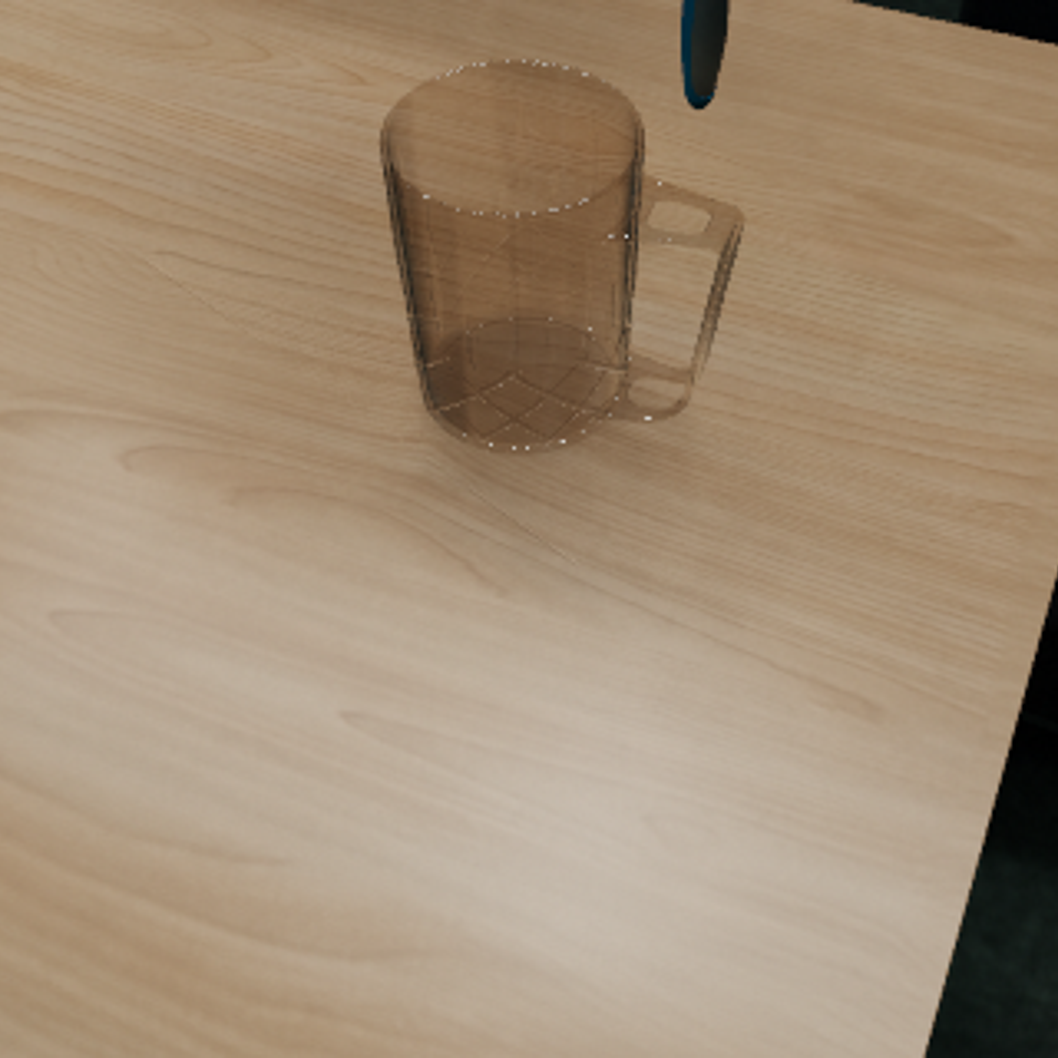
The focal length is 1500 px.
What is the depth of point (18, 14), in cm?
66.2
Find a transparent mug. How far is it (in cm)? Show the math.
Pixel: (547, 358)
Endpoints: (538, 63), (603, 426)
Size in pixels = √((603 - 538)² + (426 - 63)²) = 369 px
Actual size ≈ 11.4 cm
Distance = focal length × actual size / size in pixels = 1500 × 11.4 / 369 = 46.3 cm
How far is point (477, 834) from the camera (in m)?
0.40
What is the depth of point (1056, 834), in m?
1.10
